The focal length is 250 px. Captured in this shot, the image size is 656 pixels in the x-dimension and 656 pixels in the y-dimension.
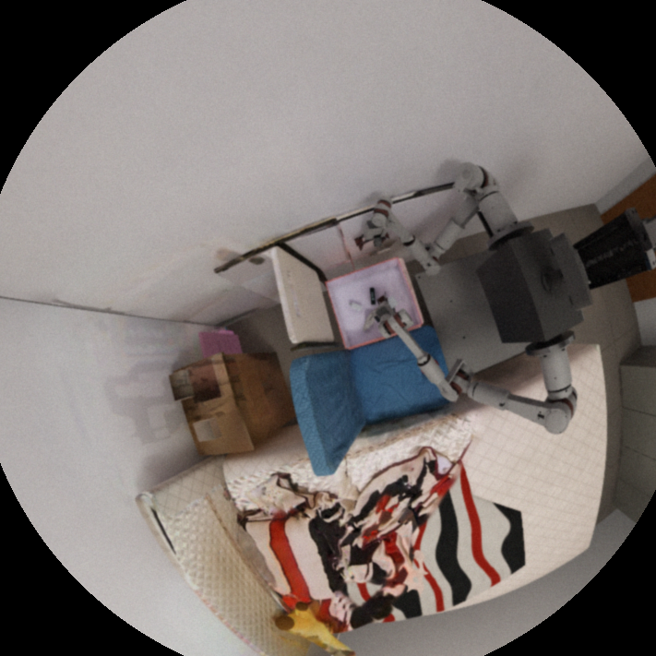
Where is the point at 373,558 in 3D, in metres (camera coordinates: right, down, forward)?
(0.208, 1.108, 0.811)

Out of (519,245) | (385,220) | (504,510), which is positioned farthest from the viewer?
(504,510)

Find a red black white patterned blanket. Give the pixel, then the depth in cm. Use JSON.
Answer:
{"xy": [288, 539], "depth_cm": 86.4}

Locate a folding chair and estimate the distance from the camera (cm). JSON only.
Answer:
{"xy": [302, 281], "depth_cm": 82.5}

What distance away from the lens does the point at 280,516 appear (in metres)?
0.94

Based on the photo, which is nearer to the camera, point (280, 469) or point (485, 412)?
point (485, 412)

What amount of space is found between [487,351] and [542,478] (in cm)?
72.1

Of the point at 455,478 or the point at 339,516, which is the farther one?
the point at 339,516

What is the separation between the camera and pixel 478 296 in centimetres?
106.1

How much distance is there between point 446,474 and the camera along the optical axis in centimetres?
81.8

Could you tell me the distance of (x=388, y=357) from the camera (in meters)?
1.10

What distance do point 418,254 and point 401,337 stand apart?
0.33 metres

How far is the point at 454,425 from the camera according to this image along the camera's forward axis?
2.856 feet

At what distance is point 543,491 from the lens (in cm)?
68.1

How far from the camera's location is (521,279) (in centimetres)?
47.5

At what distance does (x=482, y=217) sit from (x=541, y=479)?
118.3 centimetres

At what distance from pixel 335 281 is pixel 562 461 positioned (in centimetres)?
144.1

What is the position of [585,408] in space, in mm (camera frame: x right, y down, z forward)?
(1210, 380, 667)

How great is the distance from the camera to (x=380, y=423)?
1072 mm
